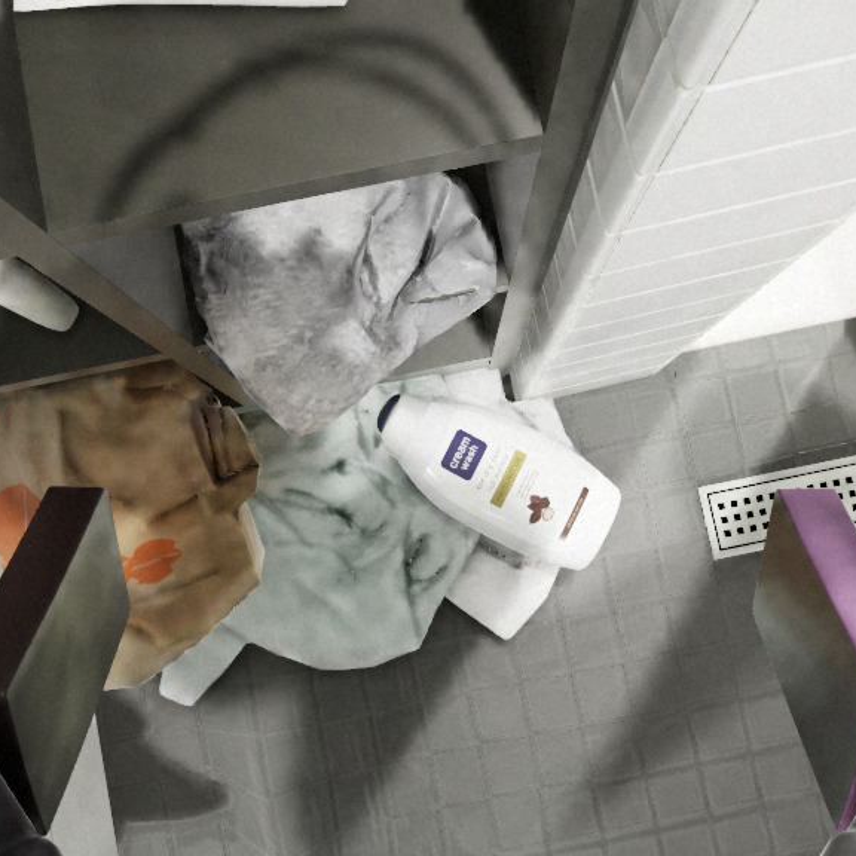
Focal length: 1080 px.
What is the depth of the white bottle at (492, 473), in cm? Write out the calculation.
True span ≈ 22.9 cm
Endpoints: (377, 416), (607, 531)
Span in pixels = √((607 - 377)² + (531 - 416)²) = 257 px
Distance = focal length × true span / span in pixels = 1080 × 22.9 / 257 = 96.2 cm
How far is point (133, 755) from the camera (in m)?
1.02
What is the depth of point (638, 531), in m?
1.04
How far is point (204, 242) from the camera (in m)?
0.60
